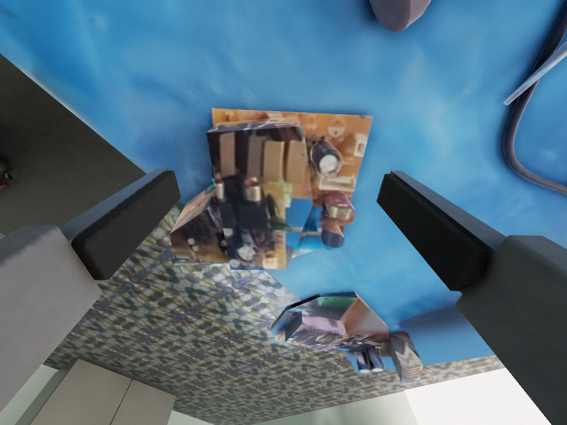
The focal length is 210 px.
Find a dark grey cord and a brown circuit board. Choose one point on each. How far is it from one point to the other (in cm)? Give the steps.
Dark grey cord: at (514, 164), depth ~ 11.9 cm
Brown circuit board: at (292, 170), depth ~ 10.2 cm
Offset in the image plane ~ 13.0 cm
Depth offset = 11.9 - 10.2 = 1.7 cm
Straight-line distance = sqrt(offset in the image plane**2 + depth offset**2) = sqrt(13.0**2 + 1.7**2) = 13.1 cm
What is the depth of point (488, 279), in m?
0.042
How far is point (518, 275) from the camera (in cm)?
3.7
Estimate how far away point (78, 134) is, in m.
0.349
